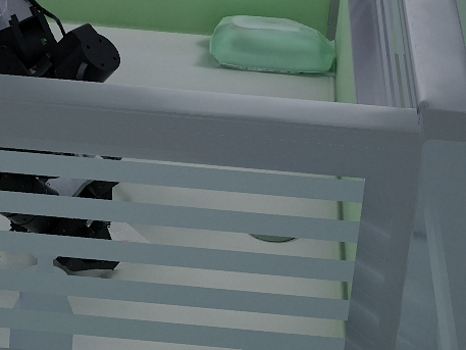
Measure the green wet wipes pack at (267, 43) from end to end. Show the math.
Actual size ≈ 17.9 cm
Endpoints: (211, 38), (334, 49)
Size in the image = √((334 − 211)² + (49 − 38)²) = 123 px
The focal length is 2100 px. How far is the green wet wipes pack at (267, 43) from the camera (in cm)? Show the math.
Distance = focal length × actual size ÷ size in the image = 2100 × 17.9 ÷ 123 = 305.6 cm
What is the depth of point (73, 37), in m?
2.544
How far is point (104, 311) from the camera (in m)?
2.404
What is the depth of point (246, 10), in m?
3.124
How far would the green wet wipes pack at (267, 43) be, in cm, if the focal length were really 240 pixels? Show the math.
Distance = focal length × actual size ÷ size in the image = 240 × 17.9 ÷ 123 = 34.9 cm
